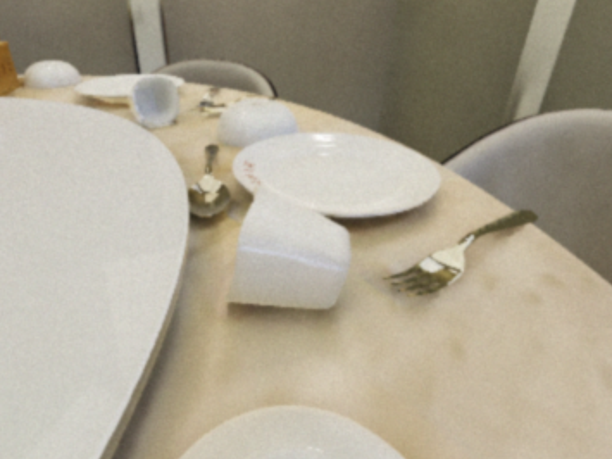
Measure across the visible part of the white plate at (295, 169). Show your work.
Actual size ≈ 19.6 cm
Opposite edges: (234, 175), (439, 175)
Apparent size = 439 - 234 = 205 px
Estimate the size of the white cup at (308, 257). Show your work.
Actual size ≈ 6.6 cm
Opposite edges: (238, 242), (349, 267)
Apparent size = √((349 - 238)² + (267 - 242)²) = 114 px
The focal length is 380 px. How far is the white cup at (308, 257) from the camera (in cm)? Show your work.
Depth = focal length · actual size / apparent size = 380 · 6.6 / 114 = 22.0 cm
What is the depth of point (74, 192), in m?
0.325
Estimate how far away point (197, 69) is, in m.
1.029
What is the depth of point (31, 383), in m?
0.163
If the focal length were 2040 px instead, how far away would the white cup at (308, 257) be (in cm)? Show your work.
Depth = focal length · actual size / apparent size = 2040 · 6.6 / 114 = 118.1 cm
